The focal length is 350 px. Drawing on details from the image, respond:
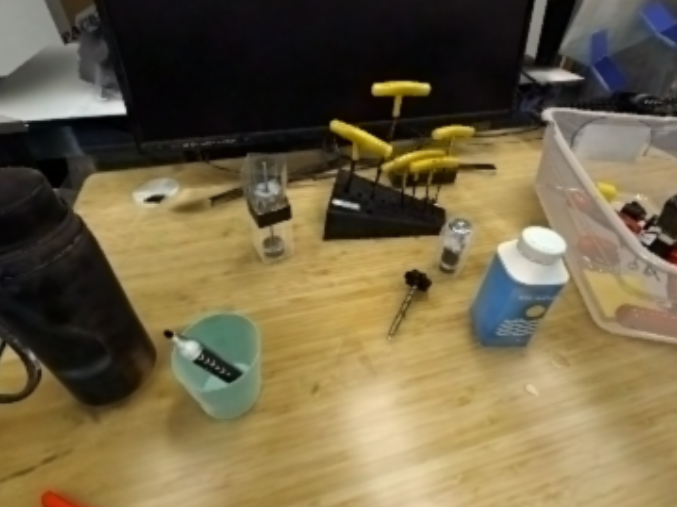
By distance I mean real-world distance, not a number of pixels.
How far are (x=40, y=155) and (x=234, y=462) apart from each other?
3.277ft

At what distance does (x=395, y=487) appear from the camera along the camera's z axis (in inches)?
13.04

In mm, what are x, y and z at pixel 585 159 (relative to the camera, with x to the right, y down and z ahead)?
(448, -176, 631)

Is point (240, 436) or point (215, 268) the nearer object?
point (240, 436)

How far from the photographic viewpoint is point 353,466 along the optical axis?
341 millimetres

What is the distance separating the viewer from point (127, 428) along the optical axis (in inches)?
14.00

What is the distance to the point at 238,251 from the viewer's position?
526mm

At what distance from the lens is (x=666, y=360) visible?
0.425 metres

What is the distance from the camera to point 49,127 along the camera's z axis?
840 mm

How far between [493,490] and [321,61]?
0.606m

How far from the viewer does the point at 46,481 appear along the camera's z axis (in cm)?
32.5

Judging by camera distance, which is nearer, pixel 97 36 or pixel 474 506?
pixel 474 506

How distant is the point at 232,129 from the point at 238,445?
47.1 centimetres

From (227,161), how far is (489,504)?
0.659 metres

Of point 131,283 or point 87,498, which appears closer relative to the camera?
point 87,498

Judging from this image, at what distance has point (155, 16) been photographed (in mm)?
481

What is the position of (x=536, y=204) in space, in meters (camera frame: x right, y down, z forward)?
(0.356, -0.093, 0.633)
